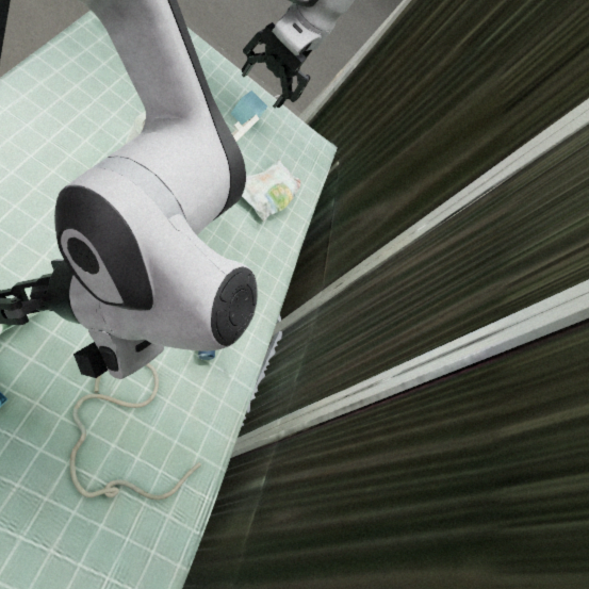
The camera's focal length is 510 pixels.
[request] Which is closer to the camera if you compare the white snack bag located at (278, 186) and the point at (248, 83)?
[reply] the white snack bag located at (278, 186)
[request] Which is closer to the camera if you compare the point at (228, 70) and the point at (144, 527)?
[reply] the point at (144, 527)
[request] Which is closer to the camera if you compare the point at (50, 131) and the point at (285, 257)?
[reply] the point at (50, 131)
[request] what is distance of the point at (281, 176) to the camera
Answer in mm.
[reply] 1105 millimetres
[request] Give the depth of the point at (321, 165) relative to the camera. Answer in mm.
[reply] 1270 millimetres
